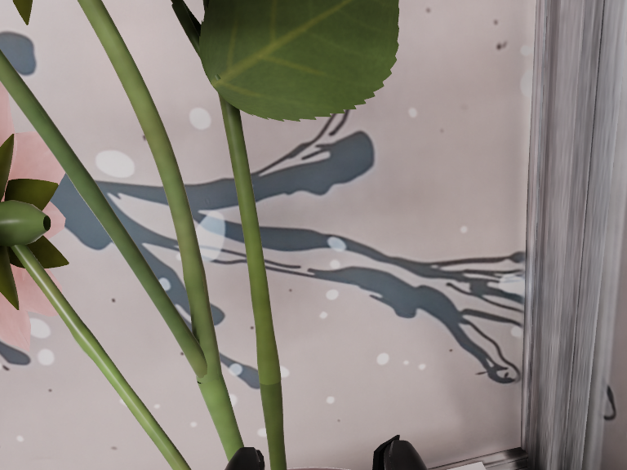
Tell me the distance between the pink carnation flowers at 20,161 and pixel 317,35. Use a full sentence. In the real scene, the pink carnation flowers at 20,161 and pixel 317,35 are separated by 87 millimeters, point to point.
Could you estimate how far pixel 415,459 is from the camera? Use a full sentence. The z-distance from the camera to pixel 415,459 is 90 millimeters.
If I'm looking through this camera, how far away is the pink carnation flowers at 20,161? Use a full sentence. The pink carnation flowers at 20,161 appears at a camera distance of 157 millimeters.
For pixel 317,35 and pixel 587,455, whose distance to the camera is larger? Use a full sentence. Of pixel 317,35 and pixel 587,455, the camera is farther from pixel 587,455.
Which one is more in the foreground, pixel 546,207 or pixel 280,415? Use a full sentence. For pixel 546,207 versus pixel 280,415, closer to the camera is pixel 280,415.
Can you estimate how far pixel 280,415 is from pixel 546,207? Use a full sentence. Between pixel 546,207 and pixel 280,415, the distance is 243 millimeters.
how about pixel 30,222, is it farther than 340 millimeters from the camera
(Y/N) N.
